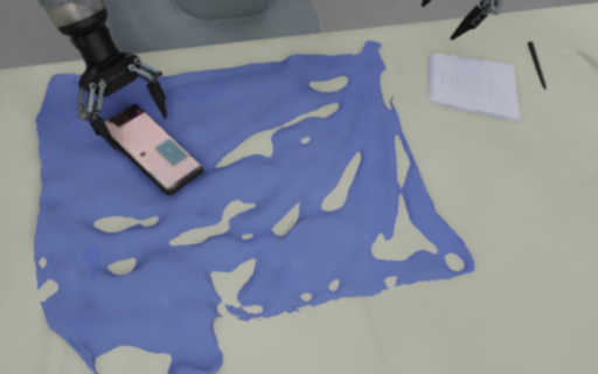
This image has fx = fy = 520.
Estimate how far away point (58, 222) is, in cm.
73.6
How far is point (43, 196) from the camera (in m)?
0.75
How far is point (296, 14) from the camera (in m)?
1.38
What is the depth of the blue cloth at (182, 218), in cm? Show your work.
True span: about 62.0 cm
Endpoints: (35, 234), (428, 192)
Span in the image = sqrt((428 - 35)^2 + (234 - 192)^2) = 395 px
Depth = focal length * true span / span in the image = 520 * 62.0 / 395 = 81.6 cm
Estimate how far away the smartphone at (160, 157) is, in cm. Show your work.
True span: about 16.3 cm
Endpoints: (116, 113), (186, 183)
Span in the image = sqrt((186 - 116)^2 + (183 - 113)^2) = 99 px
Depth = focal length * true span / span in the image = 520 * 16.3 / 99 = 85.6 cm
